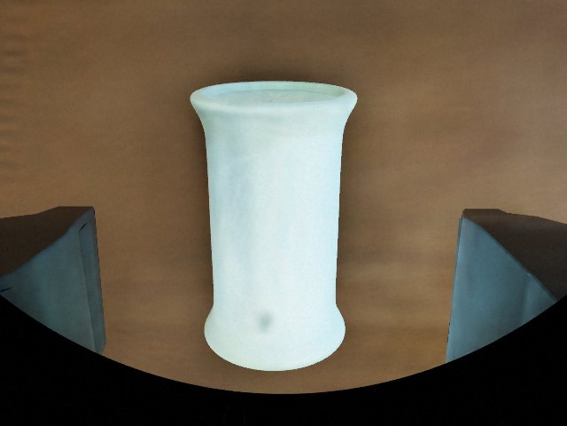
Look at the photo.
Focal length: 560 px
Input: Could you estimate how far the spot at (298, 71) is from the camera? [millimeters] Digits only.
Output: 113
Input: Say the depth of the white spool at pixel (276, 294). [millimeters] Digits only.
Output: 100
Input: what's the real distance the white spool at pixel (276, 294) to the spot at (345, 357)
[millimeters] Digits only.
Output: 46
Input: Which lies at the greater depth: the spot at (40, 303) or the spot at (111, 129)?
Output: spot at (111, 129)
